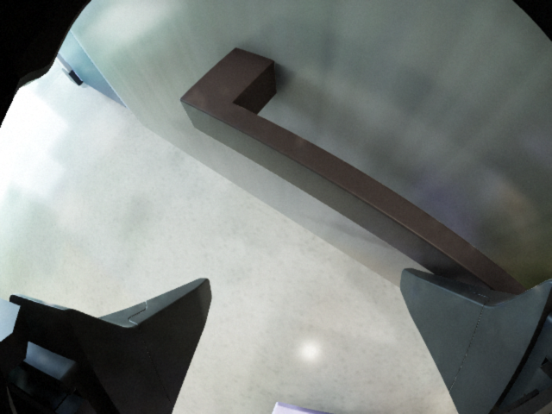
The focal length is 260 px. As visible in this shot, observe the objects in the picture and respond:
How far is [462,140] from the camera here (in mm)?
72

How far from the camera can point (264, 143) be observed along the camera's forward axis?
8.5 cm

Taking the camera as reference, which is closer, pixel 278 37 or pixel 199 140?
pixel 278 37

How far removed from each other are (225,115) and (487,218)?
121 mm

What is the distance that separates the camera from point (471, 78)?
5.2 centimetres

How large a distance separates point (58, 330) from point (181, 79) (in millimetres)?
171

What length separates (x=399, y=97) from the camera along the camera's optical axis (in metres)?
0.077

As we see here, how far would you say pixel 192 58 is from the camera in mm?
129

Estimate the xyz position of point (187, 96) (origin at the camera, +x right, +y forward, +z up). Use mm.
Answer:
(-36, 94, 45)

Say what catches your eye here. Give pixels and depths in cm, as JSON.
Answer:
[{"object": "pale blue panel", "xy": [90, 73], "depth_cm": 69.3}]

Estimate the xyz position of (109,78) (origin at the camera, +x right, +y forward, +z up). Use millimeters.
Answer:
(-211, 256, 164)

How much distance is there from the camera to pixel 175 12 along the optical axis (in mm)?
97

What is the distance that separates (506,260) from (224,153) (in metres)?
0.246

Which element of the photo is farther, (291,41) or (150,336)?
(291,41)

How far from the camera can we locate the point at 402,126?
0.087m

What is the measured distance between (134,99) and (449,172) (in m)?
0.335

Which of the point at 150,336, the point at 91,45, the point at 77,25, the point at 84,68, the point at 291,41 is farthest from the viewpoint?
the point at 84,68

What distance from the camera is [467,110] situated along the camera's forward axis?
0.202 ft
